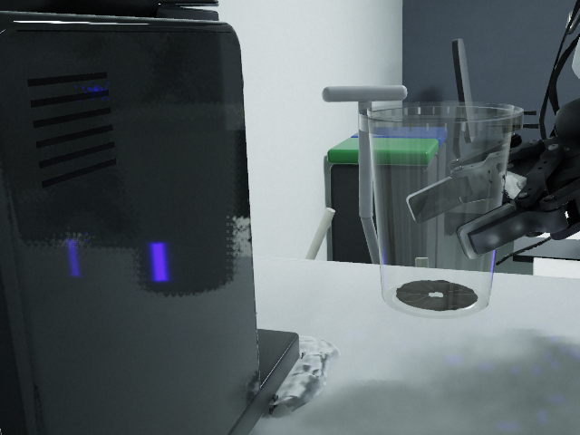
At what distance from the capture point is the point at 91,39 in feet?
0.73

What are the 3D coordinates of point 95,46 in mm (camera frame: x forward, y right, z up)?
(227, -68, 59)

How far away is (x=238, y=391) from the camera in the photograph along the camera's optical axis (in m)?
0.37

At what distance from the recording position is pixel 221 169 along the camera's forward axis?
0.33 m

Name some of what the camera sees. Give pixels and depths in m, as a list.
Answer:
- clear plastic container [417, 245]: 0.407 m

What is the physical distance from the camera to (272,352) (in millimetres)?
448

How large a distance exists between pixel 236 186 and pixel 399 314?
0.26 metres

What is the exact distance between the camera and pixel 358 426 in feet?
1.30

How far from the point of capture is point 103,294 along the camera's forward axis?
0.24m

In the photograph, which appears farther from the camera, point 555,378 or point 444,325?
point 444,325

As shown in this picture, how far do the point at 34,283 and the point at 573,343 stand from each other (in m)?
0.42

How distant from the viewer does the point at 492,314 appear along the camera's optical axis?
1.805ft

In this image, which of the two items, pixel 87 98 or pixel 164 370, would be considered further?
pixel 164 370

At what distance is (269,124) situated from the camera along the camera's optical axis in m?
2.00

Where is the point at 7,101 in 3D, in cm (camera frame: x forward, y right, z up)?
(18.8, -8.1, 3.3)

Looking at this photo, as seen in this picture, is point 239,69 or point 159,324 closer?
point 159,324

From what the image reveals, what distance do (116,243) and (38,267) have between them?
0.04 m

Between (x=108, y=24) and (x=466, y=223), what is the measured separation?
0.814 feet
